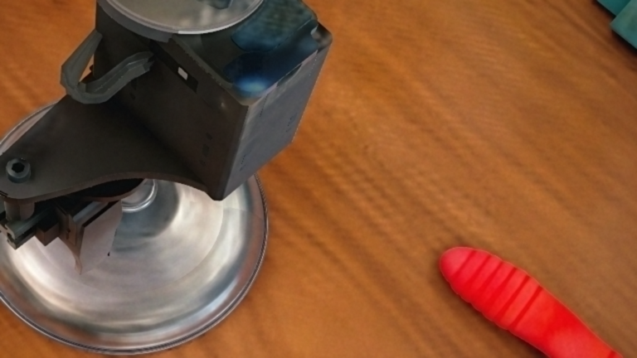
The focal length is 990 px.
Query: How distant is the red handled fork at column 514, row 295 from the spot at column 629, row 143 (centimetres)? Answer in JSON.
Result: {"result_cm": 9.9}
Query: If you measured straight from the spot at column 370, row 7 to the spot at column 622, row 187 with a ruler, what would you get (centimetres)? Answer in JSON.
Result: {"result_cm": 11.9}
Query: How far off is the spot at column 629, row 143 from whoever took this picture (centimetres)? Answer in JSON.
Result: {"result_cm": 38.9}
Query: how far the spot at column 87, row 284 from the spot at column 35, row 285
In centimetres, please. Answer in JSON.
Result: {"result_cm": 1.5}
Query: Which is at less depth: the spot at column 31, row 275 or the spot at column 370, row 7? Answer in JSON.
Result: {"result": "spot at column 31, row 275"}
Query: the depth at the red handled fork at column 514, row 295 (centimetres)? Answer in JSON.
Result: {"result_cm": 32.7}
Query: Of the two, the spot at column 550, row 152 and the spot at column 87, row 284, which one is farther back? Answer in JSON.
Result: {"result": "spot at column 550, row 152"}
